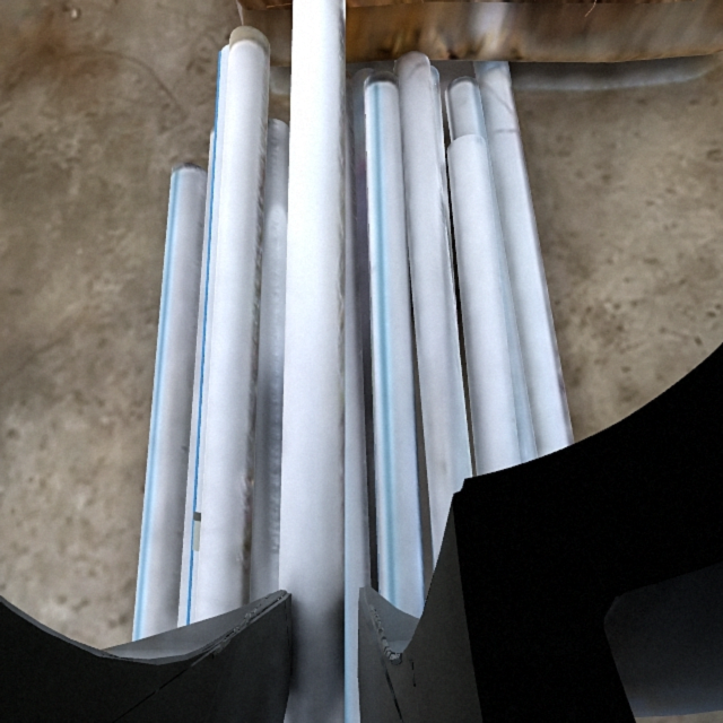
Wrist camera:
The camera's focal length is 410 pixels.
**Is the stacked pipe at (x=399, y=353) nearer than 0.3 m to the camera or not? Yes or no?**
Yes.

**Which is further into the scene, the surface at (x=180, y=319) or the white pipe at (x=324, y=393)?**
surface at (x=180, y=319)

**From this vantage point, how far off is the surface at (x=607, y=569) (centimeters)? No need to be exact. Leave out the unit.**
2

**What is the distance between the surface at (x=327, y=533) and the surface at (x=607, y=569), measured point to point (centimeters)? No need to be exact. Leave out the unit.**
9

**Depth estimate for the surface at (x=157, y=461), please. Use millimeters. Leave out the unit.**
161

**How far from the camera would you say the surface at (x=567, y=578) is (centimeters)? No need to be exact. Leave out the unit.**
2

